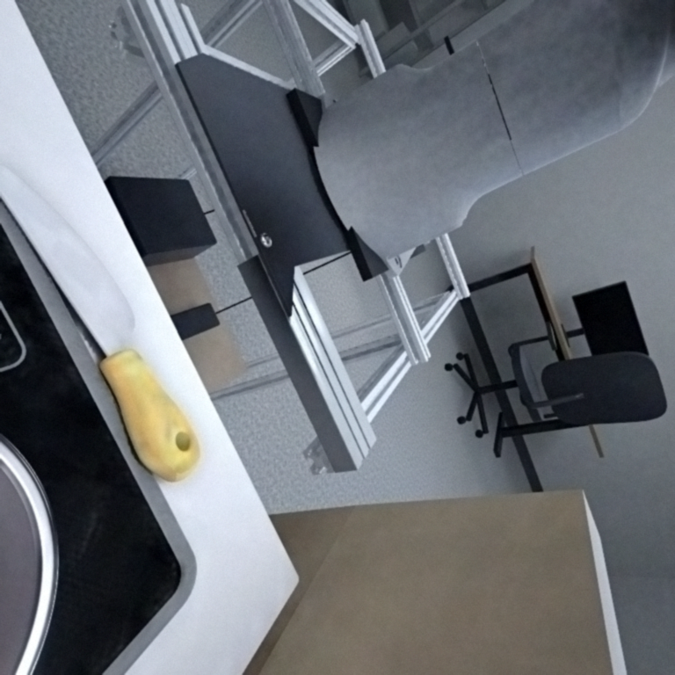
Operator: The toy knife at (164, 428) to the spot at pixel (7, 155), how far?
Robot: 11.9 centimeters
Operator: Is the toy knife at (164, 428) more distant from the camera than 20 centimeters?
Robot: No
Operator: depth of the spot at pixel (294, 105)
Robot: 33.0 centimeters
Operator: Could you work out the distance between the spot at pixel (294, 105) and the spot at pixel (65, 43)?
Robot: 104.4 centimeters
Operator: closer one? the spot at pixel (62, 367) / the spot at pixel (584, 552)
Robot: The spot at pixel (62, 367)
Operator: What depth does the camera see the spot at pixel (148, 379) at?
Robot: 15.5 centimeters
